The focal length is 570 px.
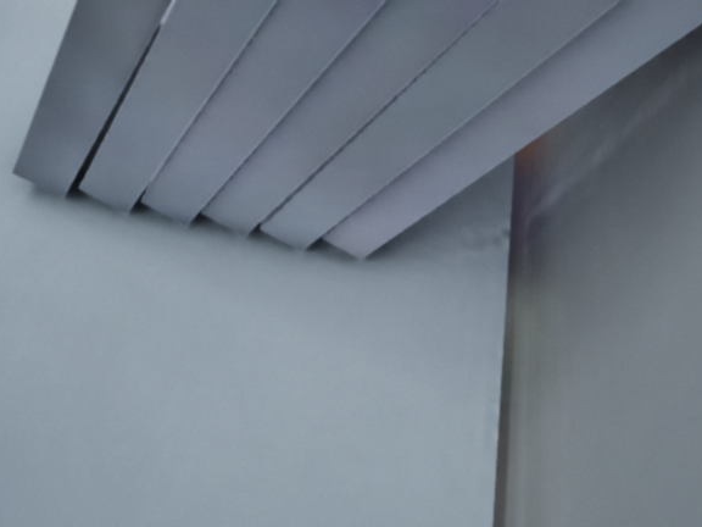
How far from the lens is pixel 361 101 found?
16.0 centimetres

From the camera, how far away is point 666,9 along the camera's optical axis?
0.12 meters

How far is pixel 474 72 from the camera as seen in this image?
145mm

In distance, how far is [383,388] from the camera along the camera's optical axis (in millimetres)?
204

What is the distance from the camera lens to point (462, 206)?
0.25 metres

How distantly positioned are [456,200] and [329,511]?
140 mm

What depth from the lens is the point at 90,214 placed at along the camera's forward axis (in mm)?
225

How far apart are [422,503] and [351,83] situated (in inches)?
5.19

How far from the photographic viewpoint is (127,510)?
173mm

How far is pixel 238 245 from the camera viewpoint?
0.23 metres

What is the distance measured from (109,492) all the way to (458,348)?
0.416 feet

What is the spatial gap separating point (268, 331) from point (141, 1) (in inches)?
4.44

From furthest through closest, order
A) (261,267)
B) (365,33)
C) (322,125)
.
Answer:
(261,267)
(322,125)
(365,33)

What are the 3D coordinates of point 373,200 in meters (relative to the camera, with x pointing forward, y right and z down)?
(0.198, 0.008, -0.022)

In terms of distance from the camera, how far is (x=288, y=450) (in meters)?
0.19

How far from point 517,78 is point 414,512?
5.29 inches

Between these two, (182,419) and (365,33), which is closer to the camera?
(365,33)

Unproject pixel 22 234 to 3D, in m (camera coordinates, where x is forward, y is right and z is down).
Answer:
(0.216, -0.122, -0.011)

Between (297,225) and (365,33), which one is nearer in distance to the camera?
(365,33)

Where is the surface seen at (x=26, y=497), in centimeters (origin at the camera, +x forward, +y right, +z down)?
(17.1, -9.5, 6.9)

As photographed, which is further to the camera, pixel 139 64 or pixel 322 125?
pixel 139 64

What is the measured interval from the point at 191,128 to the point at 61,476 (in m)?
0.11

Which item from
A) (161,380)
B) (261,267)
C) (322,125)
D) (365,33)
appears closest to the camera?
(365,33)
